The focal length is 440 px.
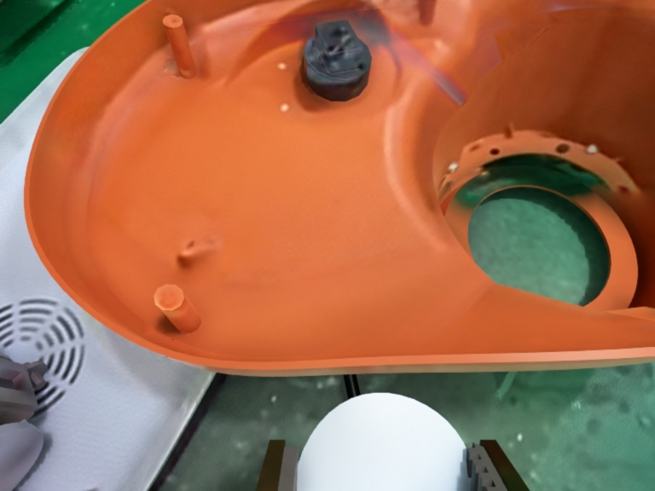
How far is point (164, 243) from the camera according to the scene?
17.4 centimetres

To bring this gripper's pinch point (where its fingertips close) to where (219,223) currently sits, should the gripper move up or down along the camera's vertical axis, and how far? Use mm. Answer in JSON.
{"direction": "up", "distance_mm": 60}

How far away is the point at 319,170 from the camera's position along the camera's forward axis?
198 mm

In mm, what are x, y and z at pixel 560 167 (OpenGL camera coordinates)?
(149, 50, -280)

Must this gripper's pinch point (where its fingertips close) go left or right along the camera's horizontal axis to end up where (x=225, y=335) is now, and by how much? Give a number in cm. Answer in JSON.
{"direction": "left", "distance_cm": 4.8}

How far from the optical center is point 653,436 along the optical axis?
22.1 cm

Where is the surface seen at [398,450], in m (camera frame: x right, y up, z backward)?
(0.016, -0.046, -0.099)

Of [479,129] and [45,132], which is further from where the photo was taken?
[479,129]

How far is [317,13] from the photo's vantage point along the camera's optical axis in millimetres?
223

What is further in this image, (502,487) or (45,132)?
(45,132)

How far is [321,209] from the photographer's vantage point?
187 millimetres

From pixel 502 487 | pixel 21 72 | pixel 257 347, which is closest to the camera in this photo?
pixel 502 487

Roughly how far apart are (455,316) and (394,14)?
0.522ft

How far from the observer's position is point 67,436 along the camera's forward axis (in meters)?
0.197

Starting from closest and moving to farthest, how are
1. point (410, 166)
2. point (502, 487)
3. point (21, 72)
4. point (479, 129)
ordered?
point (502, 487) → point (410, 166) → point (479, 129) → point (21, 72)

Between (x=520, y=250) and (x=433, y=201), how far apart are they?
0.103 meters

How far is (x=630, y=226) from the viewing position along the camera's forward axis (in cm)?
26.2

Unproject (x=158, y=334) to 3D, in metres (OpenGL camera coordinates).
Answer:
(-0.058, -0.031, -0.150)

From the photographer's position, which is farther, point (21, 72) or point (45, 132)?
point (21, 72)

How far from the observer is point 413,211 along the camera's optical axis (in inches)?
7.50

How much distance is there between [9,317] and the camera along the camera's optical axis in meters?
0.221

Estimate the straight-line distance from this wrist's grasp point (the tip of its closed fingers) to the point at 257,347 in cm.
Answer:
6.1

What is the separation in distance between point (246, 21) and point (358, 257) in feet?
0.455

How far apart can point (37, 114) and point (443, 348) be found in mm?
275

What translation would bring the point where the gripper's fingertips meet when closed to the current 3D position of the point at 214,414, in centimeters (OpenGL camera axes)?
(-6.8, -3.3, -11.5)

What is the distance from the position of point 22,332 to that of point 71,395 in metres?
0.043

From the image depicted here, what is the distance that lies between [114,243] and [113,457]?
0.320 feet
